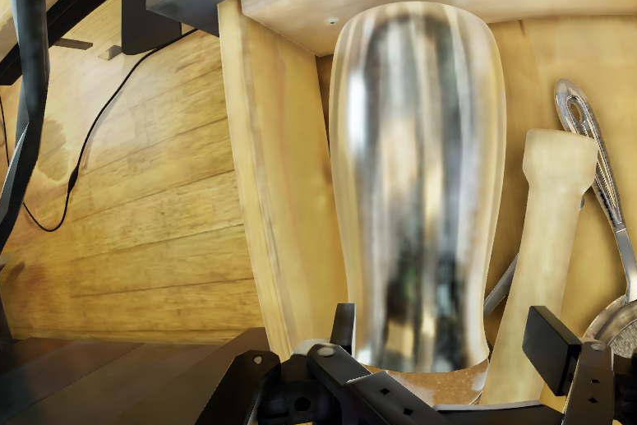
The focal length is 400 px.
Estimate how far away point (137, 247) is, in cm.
107.7
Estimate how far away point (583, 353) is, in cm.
11.5
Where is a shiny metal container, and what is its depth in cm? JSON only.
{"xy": [435, 91], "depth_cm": 14.3}
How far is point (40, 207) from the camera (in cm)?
120.0
